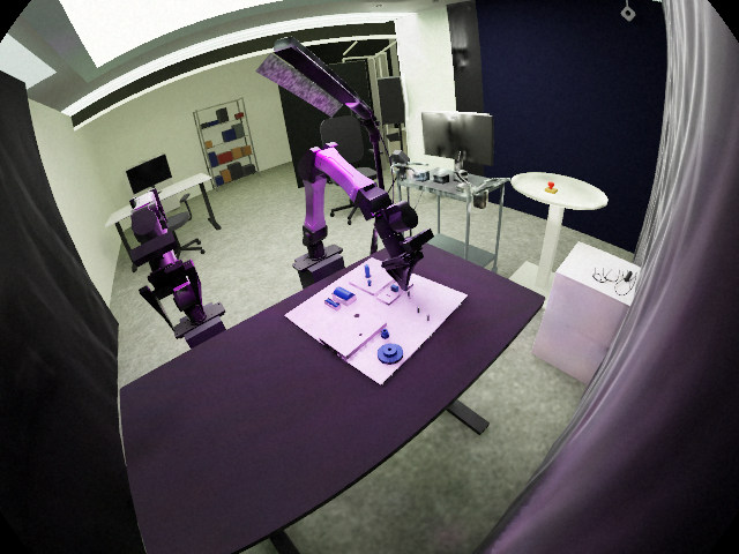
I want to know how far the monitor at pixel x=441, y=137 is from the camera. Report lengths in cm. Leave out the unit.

179.5

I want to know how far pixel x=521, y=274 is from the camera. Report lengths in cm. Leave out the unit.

210.6

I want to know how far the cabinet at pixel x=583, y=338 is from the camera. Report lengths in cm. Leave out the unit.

118.5

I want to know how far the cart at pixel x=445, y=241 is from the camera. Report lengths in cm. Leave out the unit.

228.9

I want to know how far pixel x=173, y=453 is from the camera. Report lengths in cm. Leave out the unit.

50.1

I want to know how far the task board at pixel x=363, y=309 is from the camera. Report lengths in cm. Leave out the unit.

82.8

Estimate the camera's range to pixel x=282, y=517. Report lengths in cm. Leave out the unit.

40.1

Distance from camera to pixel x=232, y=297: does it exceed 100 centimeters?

Yep.

